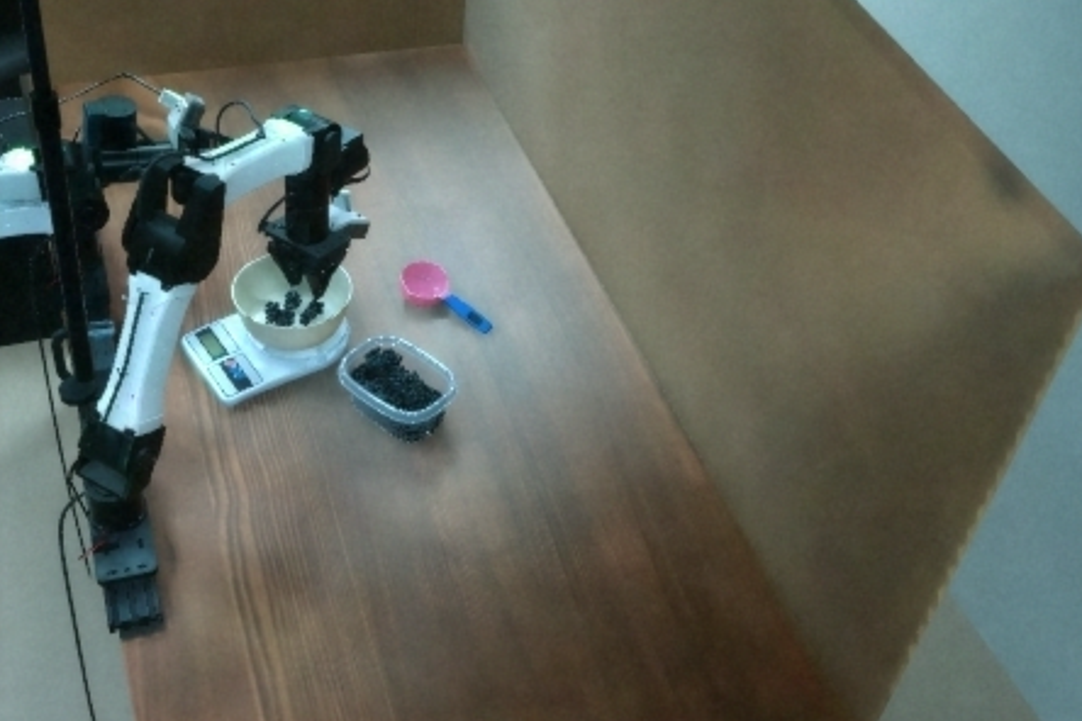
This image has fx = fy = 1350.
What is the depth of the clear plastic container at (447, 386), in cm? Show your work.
True size ≈ 12.0 cm
Edges: (369, 418), (420, 348)
Size in pixels = √((420 - 369)² + (418 - 348)²) = 87 px
Depth = focal length · true size / size in pixels = 1350 · 12.0 / 87 = 186.2 cm
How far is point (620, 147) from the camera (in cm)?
203.2
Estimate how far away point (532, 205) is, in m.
2.315
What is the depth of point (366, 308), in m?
2.071
